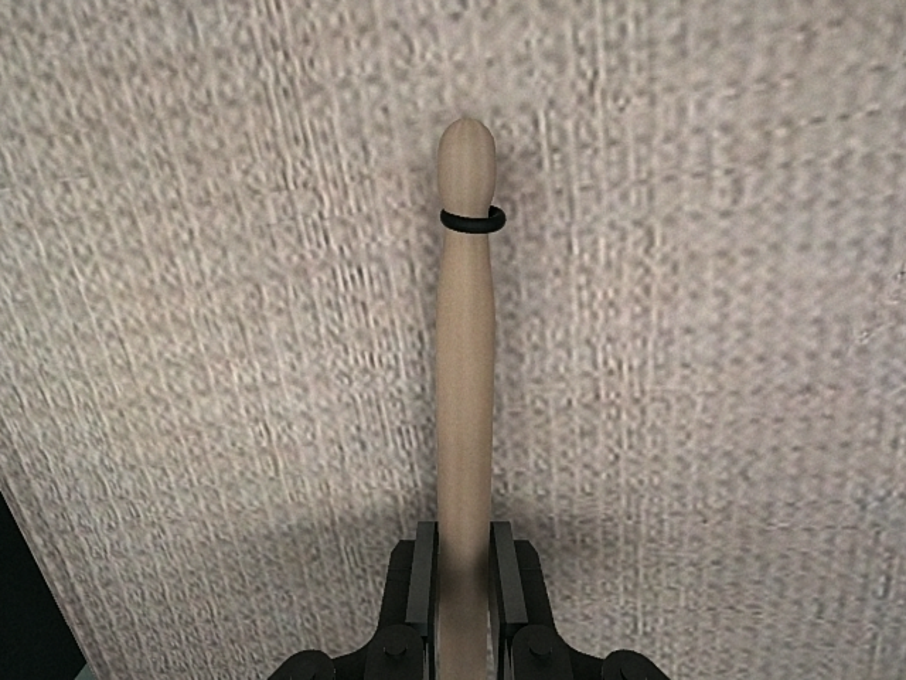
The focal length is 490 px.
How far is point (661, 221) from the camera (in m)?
0.141
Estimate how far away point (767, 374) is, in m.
0.157
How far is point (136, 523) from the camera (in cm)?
17.5
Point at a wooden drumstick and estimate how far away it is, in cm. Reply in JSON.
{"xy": [476, 176], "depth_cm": 10.5}
